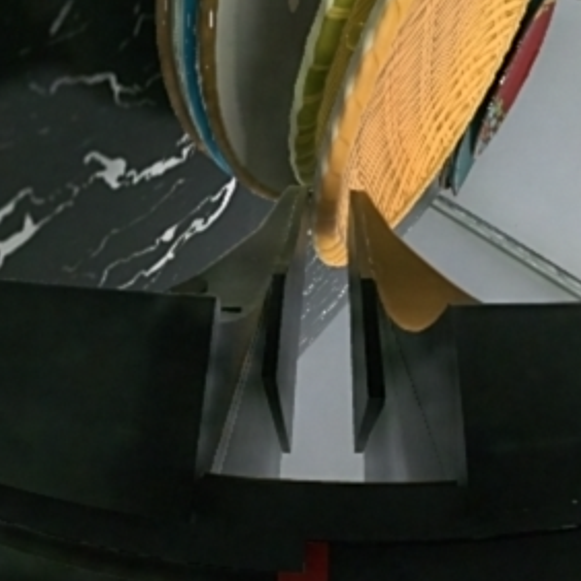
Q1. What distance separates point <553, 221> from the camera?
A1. 77.1 cm

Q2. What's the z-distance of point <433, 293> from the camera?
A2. 7.8 cm

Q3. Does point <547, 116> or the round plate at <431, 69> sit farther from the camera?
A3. point <547, 116>

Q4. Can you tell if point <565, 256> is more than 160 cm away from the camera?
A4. no

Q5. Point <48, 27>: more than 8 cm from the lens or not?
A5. yes

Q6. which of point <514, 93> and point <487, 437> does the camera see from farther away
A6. point <514, 93>

